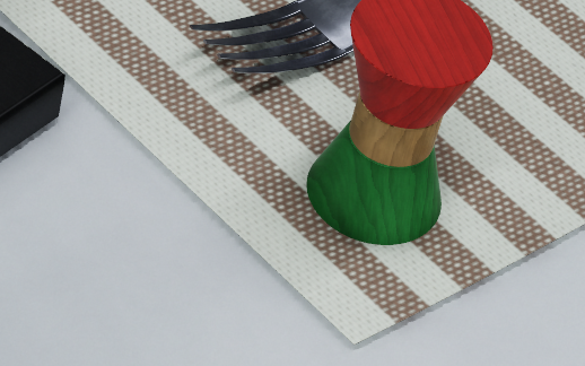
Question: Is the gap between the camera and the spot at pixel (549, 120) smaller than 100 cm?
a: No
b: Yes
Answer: b: Yes

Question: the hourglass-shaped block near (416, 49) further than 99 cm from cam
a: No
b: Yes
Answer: a: No

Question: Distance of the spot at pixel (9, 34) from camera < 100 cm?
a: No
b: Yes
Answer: b: Yes

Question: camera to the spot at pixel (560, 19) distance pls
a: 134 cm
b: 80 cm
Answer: b: 80 cm

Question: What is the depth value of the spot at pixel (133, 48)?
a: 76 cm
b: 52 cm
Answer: a: 76 cm

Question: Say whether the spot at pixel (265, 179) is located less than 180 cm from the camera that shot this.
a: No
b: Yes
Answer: b: Yes

